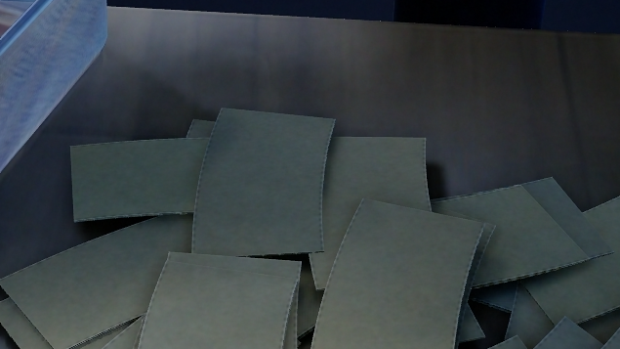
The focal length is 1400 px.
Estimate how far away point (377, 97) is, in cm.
75.5
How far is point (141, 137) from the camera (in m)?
0.721
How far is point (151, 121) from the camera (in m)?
0.730
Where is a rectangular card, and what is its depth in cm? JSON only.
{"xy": [240, 182], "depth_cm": 68.5}
